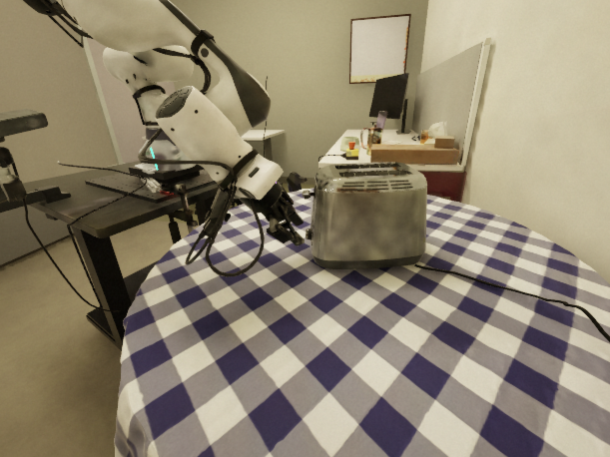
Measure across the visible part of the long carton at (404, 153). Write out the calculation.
Actual size ≈ 43.2 cm
Endpoints: (371, 153), (458, 155)
Apparent size = √((458 − 371)² + (155 − 153)²) = 87 px
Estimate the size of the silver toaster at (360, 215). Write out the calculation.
Actual size ≈ 22.2 cm
Endpoints: (311, 217), (426, 213)
Apparent size = √((426 − 311)² + (217 − 213)²) = 115 px
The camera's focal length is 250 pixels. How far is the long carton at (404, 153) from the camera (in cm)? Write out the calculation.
Distance = focal length × actual size / apparent size = 250 × 43.2 / 87 = 124.1 cm
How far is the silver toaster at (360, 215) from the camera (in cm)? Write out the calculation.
Distance = focal length × actual size / apparent size = 250 × 22.2 / 115 = 48.3 cm
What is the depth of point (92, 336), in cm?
126.2
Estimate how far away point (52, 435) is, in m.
0.88
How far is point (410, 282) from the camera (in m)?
0.47
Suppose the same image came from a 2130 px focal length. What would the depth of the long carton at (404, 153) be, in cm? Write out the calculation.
Distance = focal length × actual size / apparent size = 2130 × 43.2 / 87 = 1057.7 cm
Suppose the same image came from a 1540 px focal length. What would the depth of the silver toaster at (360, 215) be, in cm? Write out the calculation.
Distance = focal length × actual size / apparent size = 1540 × 22.2 / 115 = 297.3 cm
